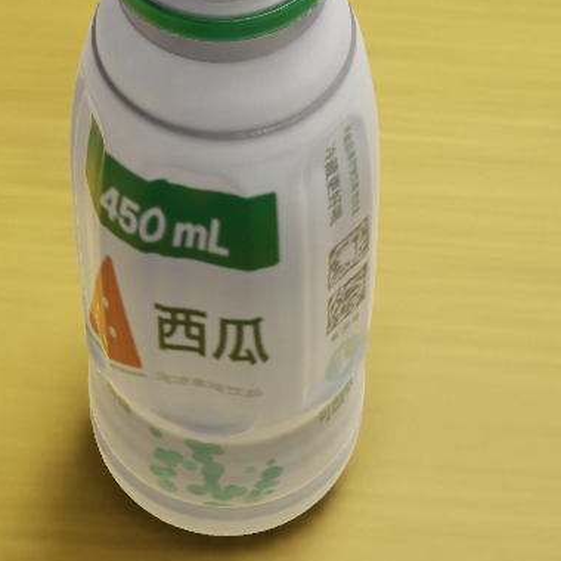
> Distance of the white bottle at pixel x=195, y=285 relative to the point at x=188, y=127 (cm)?
about 4.4 centimeters
> Which object has the greater depth, the point at x=241, y=109 or the point at x=287, y=355?
the point at x=287, y=355
> how far between the point at x=284, y=287 and the point at x=304, y=434
I need it in cm.
about 7.1 centimeters
> what depth is the white bottle at pixel x=195, y=285 at
I need it in cm.
about 38.5 centimeters
> Give the depth of the point at x=126, y=204 relative to the camera. I need it in cm.
about 37.1 centimeters
> Farther one, the point at x=304, y=434 or the point at x=284, y=287?
the point at x=304, y=434
> How far off is the point at x=188, y=127 from whoever took this picture (cm)?
about 35.1 centimeters
